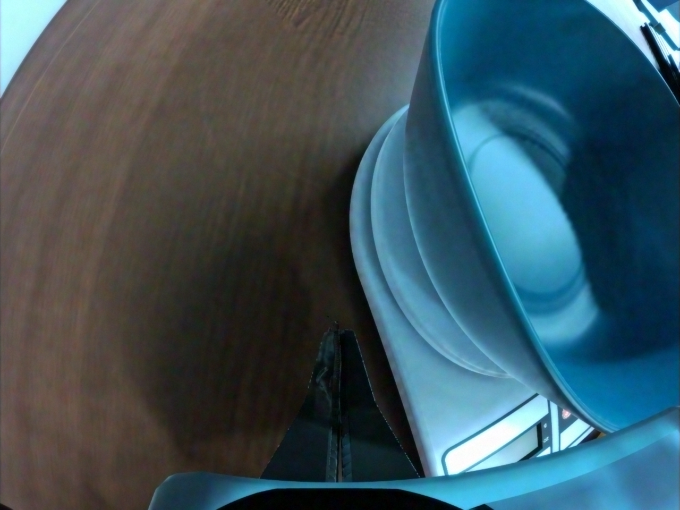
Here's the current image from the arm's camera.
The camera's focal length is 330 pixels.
Is the point at 244,162 more distant from the camera than 250 millimeters? (yes/no) Answer: No.
Not the pixel distance, the real one: how far is the point at 244,162 from the point at 261,101 in mm? Answer: Approximately 37 millimeters.
Along the viewing direction, how far away is the point at 425,20 in mm? Answer: Approximately 195 millimeters.
which one closer to camera, the point at 261,101 or the point at 94,406? Answer: The point at 94,406.
Q: distance between the point at 94,406 and the point at 425,20 in mm? Answer: Approximately 312 millimeters.
